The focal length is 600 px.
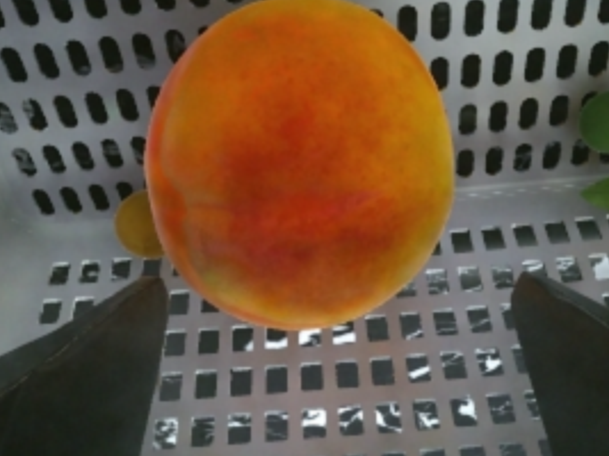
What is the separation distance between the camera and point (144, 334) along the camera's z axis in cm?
13.6

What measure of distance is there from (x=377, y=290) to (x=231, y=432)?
193mm

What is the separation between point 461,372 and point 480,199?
10.2 cm

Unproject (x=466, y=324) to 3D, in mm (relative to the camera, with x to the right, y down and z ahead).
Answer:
(49, 29, 180)

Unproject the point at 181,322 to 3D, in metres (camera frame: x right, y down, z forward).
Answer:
(-0.039, 0.030, 0.190)

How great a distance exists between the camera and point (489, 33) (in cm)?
17.0

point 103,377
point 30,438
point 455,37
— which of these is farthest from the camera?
point 455,37

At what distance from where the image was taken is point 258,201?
4.62 inches

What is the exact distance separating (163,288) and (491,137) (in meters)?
0.113

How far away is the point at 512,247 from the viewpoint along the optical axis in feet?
0.636

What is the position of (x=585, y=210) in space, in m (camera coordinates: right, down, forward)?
(0.094, -0.006, 0.198)

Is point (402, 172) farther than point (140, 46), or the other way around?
point (140, 46)

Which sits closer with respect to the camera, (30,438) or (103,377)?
(30,438)

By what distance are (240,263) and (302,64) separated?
42 millimetres

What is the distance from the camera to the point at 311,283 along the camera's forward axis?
0.124 meters

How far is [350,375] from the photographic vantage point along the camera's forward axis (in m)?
0.271

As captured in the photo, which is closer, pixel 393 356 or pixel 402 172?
pixel 402 172

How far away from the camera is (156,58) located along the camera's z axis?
174mm

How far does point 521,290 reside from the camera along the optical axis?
142 millimetres

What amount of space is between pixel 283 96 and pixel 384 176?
2.5 cm

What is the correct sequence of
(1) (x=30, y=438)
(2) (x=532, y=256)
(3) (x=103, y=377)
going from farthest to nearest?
(2) (x=532, y=256), (3) (x=103, y=377), (1) (x=30, y=438)

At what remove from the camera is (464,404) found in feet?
0.938

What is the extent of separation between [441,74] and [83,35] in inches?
4.16
